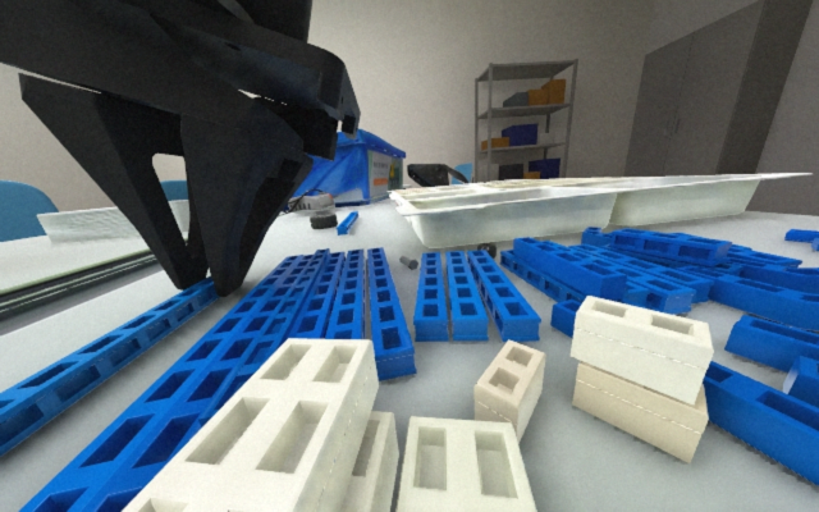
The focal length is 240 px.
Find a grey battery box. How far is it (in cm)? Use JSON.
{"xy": [301, 206], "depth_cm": 43.0}
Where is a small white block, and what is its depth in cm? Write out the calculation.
Pixel: (602, 329)
Opposite edges: (627, 378), (653, 311)
Size in pixels = √((653 − 627)² + (378 − 311)²) = 72 px
Actual size ≈ 1.2 cm
Depth = focal length × actual size ÷ size in pixels = 240 × 1.2 ÷ 72 = 4.0 cm
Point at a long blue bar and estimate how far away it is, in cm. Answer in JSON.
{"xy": [140, 419], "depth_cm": 4.5}
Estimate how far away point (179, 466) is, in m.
0.023
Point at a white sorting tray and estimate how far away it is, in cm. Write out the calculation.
Pixel: (541, 209)
Opposite edges: (407, 219), (756, 188)
Size in pixels = √((756 − 407)² + (219 − 188)²) = 350 px
Actual size ≈ 24.4 cm
Depth = focal length × actual size ÷ size in pixels = 240 × 24.4 ÷ 350 = 16.7 cm
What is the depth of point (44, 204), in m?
0.821
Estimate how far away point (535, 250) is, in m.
0.094
